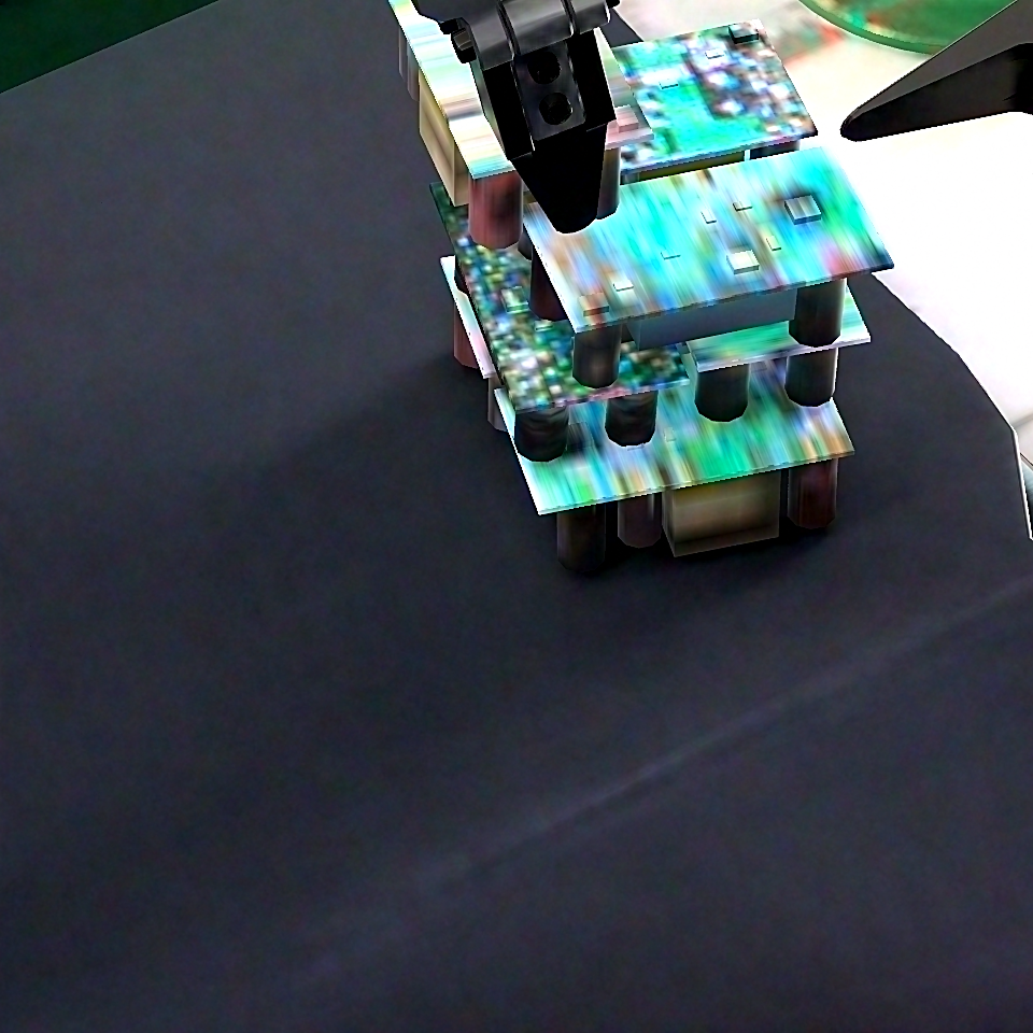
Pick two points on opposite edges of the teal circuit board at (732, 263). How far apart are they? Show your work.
Actual span ≈ 6.5 cm
Edge pixels: (529, 303), (879, 235)
Apparent span = √((879 - 529)² + (303 - 235)²) = 357 px
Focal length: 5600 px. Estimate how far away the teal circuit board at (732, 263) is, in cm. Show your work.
Distance = focal length · actual span / apparent span = 5600 · 6.5 / 357 = 102.0 cm
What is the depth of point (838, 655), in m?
1.044
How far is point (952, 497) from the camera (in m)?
1.074
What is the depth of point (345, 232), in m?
1.119
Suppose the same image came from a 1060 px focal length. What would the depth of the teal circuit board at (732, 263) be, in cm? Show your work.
Distance = focal length · actual span / apparent span = 1060 · 6.5 / 357 = 19.3 cm
